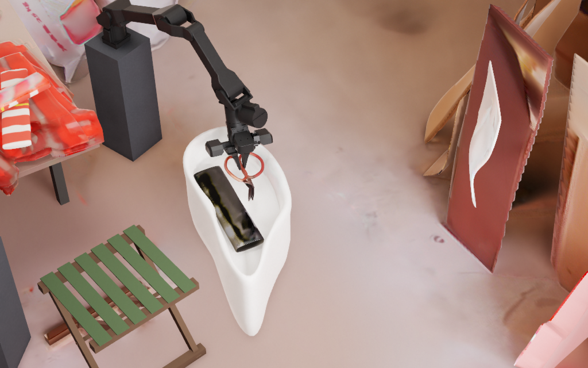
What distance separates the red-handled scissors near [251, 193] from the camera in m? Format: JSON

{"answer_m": 2.89}

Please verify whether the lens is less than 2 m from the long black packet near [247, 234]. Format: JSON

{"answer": false}

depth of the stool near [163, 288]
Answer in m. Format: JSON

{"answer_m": 2.57}

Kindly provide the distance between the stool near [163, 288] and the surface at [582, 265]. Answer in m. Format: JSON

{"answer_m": 1.15}

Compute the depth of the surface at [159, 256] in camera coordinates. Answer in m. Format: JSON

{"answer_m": 2.64}

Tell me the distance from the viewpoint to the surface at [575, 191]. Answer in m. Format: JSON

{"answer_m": 2.70}

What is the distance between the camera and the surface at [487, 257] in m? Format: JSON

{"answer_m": 2.98}

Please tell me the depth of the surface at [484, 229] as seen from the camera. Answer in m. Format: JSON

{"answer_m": 2.94}

